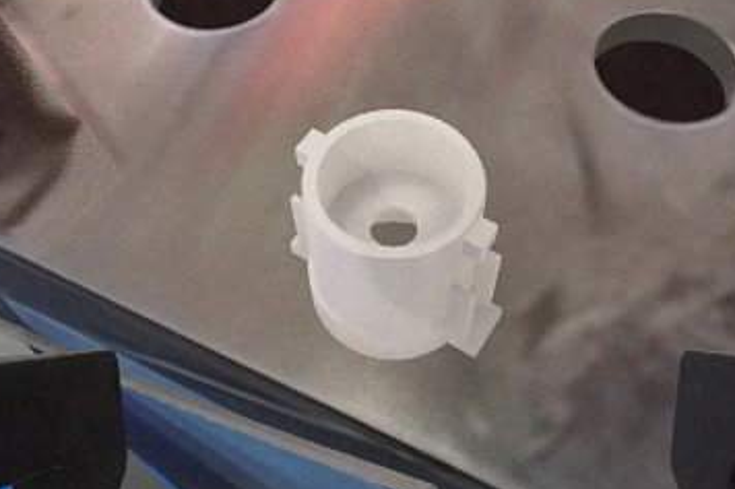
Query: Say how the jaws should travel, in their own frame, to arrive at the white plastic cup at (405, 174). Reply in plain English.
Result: To get to the white plastic cup at (405, 174): 0.2 cm to the right, 0.8 cm up and 8.9 cm forward.
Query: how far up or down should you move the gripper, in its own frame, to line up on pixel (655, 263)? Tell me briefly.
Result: Shift 1.6 cm down.
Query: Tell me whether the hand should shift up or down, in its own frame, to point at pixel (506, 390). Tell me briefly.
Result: Move the gripper down.
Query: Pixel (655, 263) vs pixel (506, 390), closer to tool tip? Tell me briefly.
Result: Pixel (506, 390) is the closer one.
